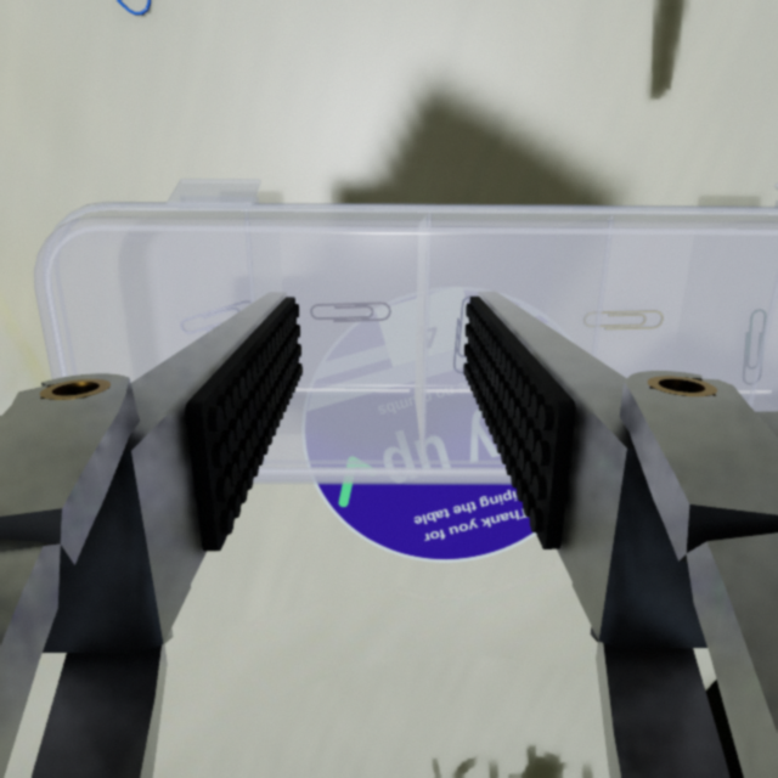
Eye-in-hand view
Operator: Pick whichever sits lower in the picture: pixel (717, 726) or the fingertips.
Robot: Pixel (717, 726).
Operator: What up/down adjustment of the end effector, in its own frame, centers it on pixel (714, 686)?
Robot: Down by 207 millimeters.
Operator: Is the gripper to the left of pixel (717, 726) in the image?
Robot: Yep.
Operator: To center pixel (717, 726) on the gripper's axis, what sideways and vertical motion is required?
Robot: Right by 164 millimeters, then down by 216 millimeters.
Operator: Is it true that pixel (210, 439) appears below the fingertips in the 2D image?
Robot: Yep.
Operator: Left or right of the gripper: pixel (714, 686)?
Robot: Right.
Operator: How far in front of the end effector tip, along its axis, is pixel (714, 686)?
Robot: 92 millimeters.
